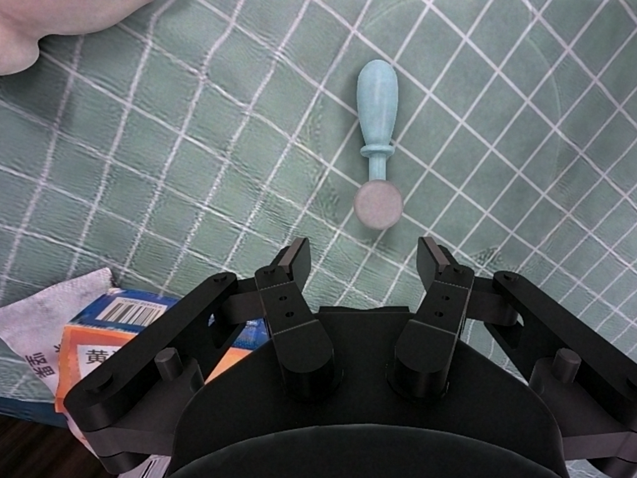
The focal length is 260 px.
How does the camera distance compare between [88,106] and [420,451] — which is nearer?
[420,451]

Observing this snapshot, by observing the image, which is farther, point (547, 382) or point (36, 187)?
point (36, 187)

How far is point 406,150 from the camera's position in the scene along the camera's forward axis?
0.220 m

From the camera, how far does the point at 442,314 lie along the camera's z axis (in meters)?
0.069

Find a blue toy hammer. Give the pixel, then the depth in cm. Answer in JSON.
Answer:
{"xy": [378, 103], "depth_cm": 18.0}

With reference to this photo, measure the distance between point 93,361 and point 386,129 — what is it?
284 millimetres

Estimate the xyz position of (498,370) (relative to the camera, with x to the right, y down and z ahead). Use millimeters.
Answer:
(46, 33, 57)

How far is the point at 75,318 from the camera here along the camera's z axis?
221 millimetres

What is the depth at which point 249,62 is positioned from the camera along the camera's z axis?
0.207 meters

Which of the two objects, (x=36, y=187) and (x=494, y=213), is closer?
(x=494, y=213)

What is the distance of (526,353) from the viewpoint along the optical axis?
0.074 metres

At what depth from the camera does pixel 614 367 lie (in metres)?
0.051

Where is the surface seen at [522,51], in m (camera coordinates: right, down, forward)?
(0.173, -0.157, 0.186)

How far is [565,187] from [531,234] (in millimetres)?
55

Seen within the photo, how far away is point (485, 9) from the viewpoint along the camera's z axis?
180mm

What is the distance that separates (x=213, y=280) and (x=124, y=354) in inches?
1.50

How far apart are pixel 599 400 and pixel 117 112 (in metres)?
0.311

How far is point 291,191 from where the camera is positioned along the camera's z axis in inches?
9.20
